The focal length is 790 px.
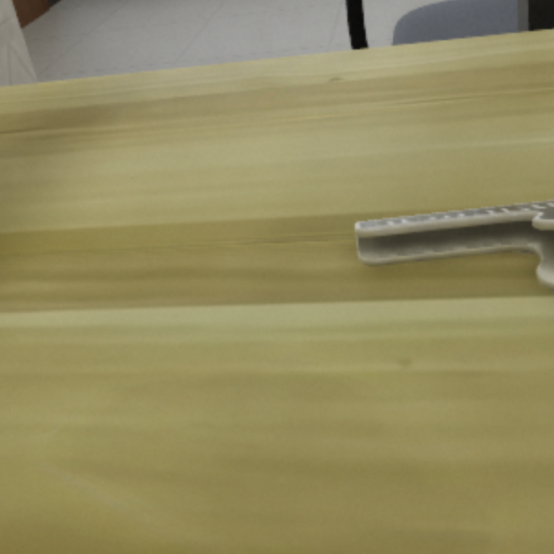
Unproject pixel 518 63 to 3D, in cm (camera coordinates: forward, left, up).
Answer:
(39.3, -12.2, 10.8)

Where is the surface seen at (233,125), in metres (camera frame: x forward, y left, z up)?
(0.382, 0.022, 0.075)

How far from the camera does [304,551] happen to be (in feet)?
0.58

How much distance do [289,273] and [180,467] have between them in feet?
0.28

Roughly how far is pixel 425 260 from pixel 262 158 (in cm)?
11.2

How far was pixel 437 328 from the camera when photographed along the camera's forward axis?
0.757 feet

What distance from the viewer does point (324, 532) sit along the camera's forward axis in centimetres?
18.0

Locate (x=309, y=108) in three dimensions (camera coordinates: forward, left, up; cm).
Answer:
(38.4, -1.6, 8.4)

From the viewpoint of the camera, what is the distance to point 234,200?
31.5 centimetres

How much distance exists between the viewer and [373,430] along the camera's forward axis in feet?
0.66

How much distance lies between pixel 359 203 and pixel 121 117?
174 mm

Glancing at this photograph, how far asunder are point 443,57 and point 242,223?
18.5cm

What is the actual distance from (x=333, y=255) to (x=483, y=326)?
0.06 m

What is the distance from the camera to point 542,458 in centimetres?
18.8

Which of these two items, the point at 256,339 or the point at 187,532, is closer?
the point at 187,532

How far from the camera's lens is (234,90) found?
0.42m

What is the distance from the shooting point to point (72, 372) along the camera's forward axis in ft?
0.78

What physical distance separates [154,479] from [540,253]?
0.13 m

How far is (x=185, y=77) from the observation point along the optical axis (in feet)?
1.50
